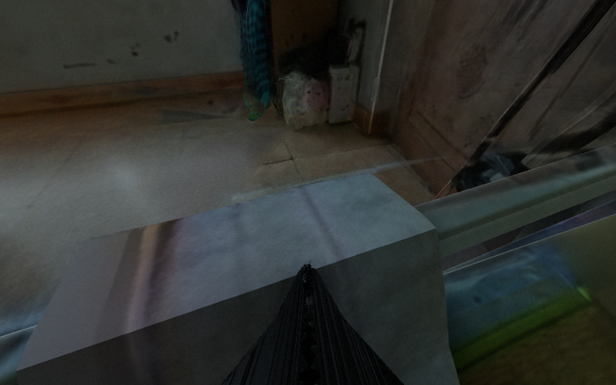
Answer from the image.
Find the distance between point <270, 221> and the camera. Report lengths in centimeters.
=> Maybe 12.8 centimeters.
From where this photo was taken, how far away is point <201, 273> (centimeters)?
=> It's about 10.4 centimeters away.
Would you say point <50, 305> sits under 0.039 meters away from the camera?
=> no
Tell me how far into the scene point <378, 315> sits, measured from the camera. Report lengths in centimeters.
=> I'd say 10.9 centimeters.
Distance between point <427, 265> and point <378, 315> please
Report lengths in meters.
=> Around 0.034 meters, point to point.
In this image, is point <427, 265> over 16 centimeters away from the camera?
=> no
